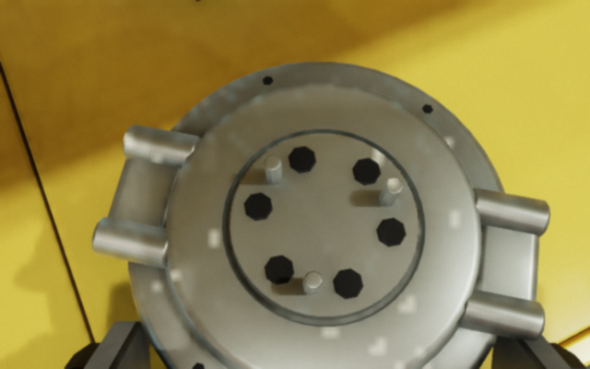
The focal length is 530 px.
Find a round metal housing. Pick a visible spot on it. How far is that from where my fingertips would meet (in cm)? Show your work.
Where the fingertips would meet: at (320, 344), depth ≈ 13.6 cm
Round metal housing: at (281, 232), depth ≈ 11.8 cm
Ahead = object depth − fingertip depth = 11.8 − 13.6 = -1.8 cm
Right of the fingertips ≈ -0.9 cm
Down from the fingertips ≈ -3.0 cm
Total distance = √(ahead² + right² + down²) = √((-1.8)² + (-0.9)² + (-3.0)²) = 3.6 cm
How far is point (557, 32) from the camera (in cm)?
22.8
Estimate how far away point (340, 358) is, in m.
0.11
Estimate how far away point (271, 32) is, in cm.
22.6
